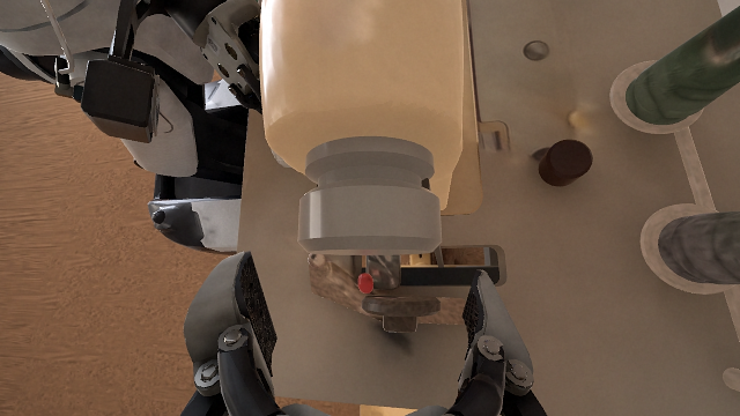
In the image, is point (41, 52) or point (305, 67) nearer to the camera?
point (305, 67)

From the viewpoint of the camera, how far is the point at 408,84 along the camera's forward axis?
11.1 centimetres

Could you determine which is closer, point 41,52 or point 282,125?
point 282,125

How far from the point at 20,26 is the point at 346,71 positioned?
0.453 m

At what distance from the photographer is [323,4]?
11.4cm

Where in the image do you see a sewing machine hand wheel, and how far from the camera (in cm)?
(350, 207), 11.8 cm

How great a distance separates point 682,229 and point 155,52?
0.619 metres

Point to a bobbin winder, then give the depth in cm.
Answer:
[333, 284], 31.9 cm

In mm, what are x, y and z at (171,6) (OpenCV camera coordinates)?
(-145, -147, 208)

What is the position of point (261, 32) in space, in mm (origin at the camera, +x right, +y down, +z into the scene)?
(-51, -82, 134)

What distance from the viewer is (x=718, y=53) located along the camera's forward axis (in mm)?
197

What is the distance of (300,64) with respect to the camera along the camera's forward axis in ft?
0.379

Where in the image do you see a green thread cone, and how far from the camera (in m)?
(673, 97), 0.233 m

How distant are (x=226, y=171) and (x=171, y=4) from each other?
0.694 metres

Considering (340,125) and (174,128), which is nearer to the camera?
(340,125)

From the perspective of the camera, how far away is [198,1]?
0.670 feet

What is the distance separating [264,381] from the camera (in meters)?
0.084

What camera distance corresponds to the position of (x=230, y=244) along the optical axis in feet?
2.840

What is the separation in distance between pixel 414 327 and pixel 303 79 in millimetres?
211

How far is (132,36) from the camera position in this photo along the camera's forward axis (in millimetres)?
197
